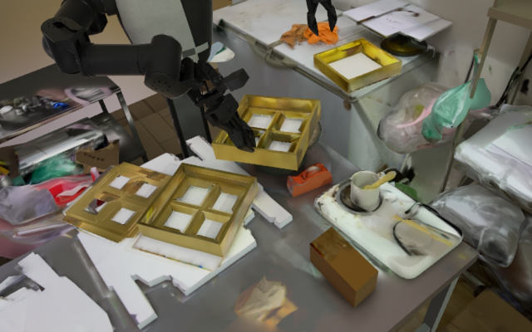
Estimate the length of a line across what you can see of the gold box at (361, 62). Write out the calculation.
True size ≈ 28.3 cm
Edges: (325, 76), (389, 53)
Size in pixels = √((389 − 325)² + (76 − 53)²) = 68 px
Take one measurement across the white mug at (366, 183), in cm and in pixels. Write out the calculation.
True size ≈ 10.4 cm
Edges: (365, 207), (368, 171)
Size in pixels = √((368 − 365)² + (207 − 171)²) = 36 px
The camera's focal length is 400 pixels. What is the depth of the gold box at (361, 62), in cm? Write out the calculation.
Distance from the camera = focal length × true size ÷ size in pixels = 400 × 28.3 ÷ 68 = 166.5 cm
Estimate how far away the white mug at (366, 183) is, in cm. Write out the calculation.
Distance from the camera = focal length × true size ÷ size in pixels = 400 × 10.4 ÷ 36 = 115.6 cm
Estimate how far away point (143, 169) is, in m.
1.382
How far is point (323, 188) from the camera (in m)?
1.274
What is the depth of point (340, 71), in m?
1.734
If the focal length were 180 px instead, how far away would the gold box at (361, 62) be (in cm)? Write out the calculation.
Distance from the camera = focal length × true size ÷ size in pixels = 180 × 28.3 ÷ 68 = 74.9 cm
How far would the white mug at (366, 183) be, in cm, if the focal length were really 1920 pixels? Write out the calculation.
Distance from the camera = focal length × true size ÷ size in pixels = 1920 × 10.4 ÷ 36 = 554.7 cm
